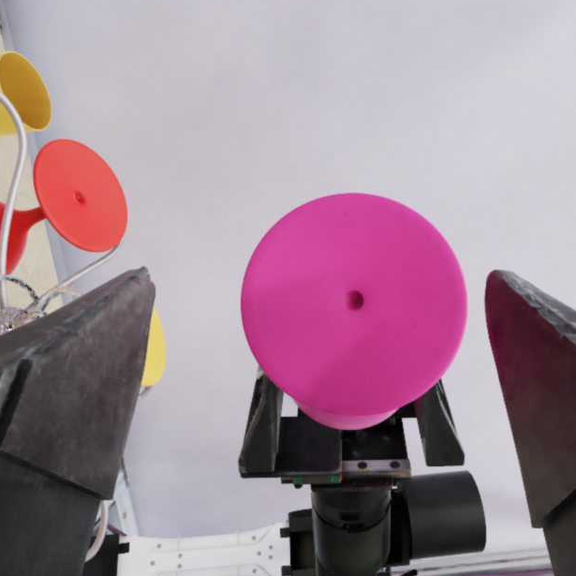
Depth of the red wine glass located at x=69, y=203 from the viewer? about 14.0in
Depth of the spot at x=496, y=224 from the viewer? about 32.3in
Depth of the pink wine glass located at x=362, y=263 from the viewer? about 7.5in
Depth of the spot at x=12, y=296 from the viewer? about 31.5in
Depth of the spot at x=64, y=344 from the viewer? about 4.2in
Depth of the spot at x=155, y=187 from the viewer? about 36.0in
